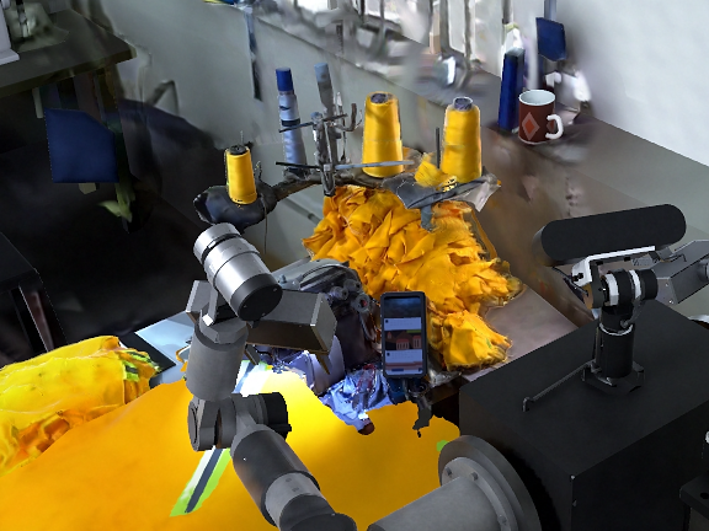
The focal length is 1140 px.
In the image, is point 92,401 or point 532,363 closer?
point 532,363

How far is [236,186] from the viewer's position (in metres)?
2.167

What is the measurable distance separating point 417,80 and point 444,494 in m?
1.673

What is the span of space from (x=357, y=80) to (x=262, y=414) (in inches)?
62.85

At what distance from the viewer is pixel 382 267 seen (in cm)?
226.8

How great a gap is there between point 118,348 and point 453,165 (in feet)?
2.428

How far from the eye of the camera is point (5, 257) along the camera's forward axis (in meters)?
3.113

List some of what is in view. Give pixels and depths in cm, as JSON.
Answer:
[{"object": "yellow thread cone", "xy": [241, 171], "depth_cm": 215.2}, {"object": "black phone", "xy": [394, 330], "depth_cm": 205.3}, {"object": "mug", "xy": [534, 110], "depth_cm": 233.6}, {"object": "thread stand", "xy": [331, 166], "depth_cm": 205.0}]

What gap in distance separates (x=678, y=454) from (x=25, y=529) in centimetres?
109.3

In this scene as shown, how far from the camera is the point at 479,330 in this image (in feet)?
6.956

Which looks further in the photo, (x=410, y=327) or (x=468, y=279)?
(x=468, y=279)

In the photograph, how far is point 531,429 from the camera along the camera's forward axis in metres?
1.173

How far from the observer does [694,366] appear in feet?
4.075

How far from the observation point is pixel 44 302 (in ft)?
10.147

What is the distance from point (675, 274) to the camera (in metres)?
1.672

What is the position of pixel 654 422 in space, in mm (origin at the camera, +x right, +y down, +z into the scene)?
(308, 161, 1170)

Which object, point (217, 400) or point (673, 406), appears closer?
point (673, 406)

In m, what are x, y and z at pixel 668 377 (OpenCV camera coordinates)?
(0.339, 0.122, 1.229)
